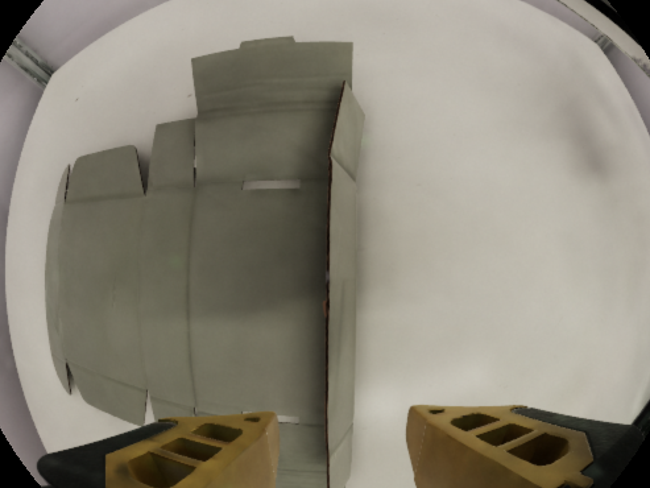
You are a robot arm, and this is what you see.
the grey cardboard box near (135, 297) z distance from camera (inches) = 5
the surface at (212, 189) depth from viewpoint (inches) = 6
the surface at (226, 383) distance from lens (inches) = 5
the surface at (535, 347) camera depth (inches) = 5
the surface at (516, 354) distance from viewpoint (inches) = 5
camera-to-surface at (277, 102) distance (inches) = 5
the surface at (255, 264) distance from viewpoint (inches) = 5
